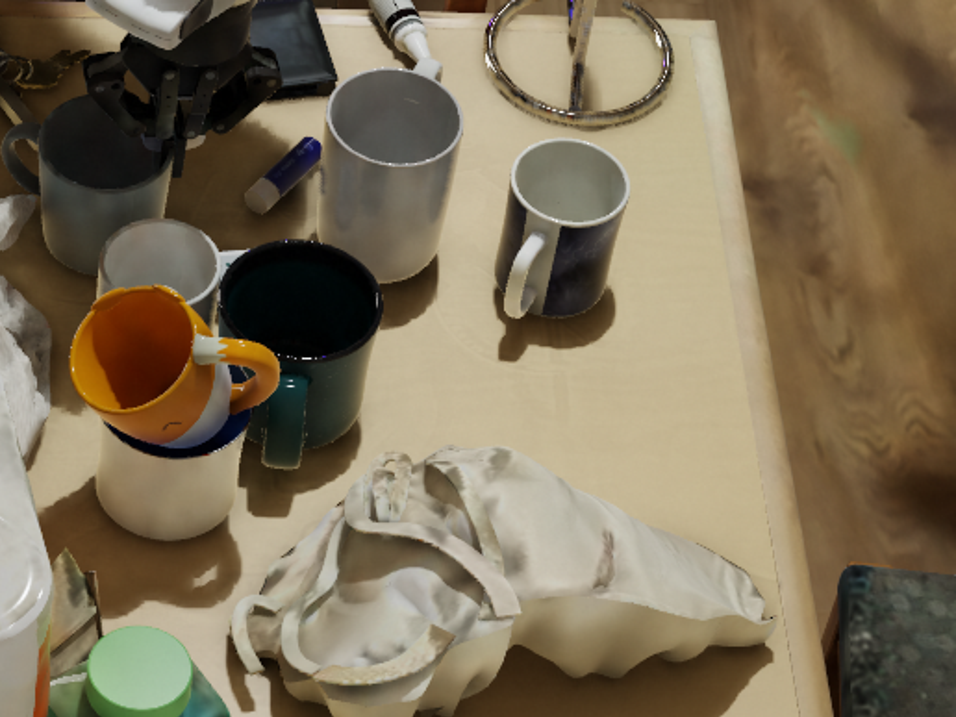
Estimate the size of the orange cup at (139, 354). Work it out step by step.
True size ≈ 11.2 cm
Edges: (83, 320), (234, 414)
Apparent size = √((234 − 83)² + (414 − 320)²) = 178 px
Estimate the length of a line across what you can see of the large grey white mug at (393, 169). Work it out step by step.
True size ≈ 8.8 cm
Edges: (320, 162), (455, 175)
Apparent size = √((455 − 320)² + (175 − 162)²) = 136 px
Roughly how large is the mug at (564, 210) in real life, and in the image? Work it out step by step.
True size ≈ 11.9 cm
Edges: (547, 316), (577, 139)
Apparent size = √((577 − 547)² + (316 − 139)²) = 180 px
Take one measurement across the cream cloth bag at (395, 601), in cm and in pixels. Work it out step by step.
True size ≈ 26.1 cm
Edges: (235, 650), (648, 525)
Apparent size = √((648 − 235)² + (650 − 525)²) = 432 px
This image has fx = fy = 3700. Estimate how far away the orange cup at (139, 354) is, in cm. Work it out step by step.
Depth = focal length × true size / apparent size = 3700 × 11.2 / 178 = 232.8 cm
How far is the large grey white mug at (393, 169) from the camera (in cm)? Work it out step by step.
Depth = focal length × true size / apparent size = 3700 × 8.8 / 136 = 239.4 cm
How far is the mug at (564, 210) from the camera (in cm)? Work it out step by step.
Depth = focal length × true size / apparent size = 3700 × 11.9 / 180 = 244.6 cm
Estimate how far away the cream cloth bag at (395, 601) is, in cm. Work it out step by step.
Depth = focal length × true size / apparent size = 3700 × 26.1 / 432 = 223.5 cm
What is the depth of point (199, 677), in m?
2.037
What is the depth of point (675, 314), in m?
2.459
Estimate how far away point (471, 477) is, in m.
2.193
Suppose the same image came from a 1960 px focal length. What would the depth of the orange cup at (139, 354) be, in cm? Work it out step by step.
Depth = focal length × true size / apparent size = 1960 × 11.2 / 178 = 123.3 cm
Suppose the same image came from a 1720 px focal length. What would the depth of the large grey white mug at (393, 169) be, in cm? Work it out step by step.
Depth = focal length × true size / apparent size = 1720 × 8.8 / 136 = 111.3 cm
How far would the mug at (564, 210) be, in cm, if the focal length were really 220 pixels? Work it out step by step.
Depth = focal length × true size / apparent size = 220 × 11.9 / 180 = 14.5 cm
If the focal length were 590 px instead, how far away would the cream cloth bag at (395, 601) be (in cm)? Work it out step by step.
Depth = focal length × true size / apparent size = 590 × 26.1 / 432 = 35.6 cm
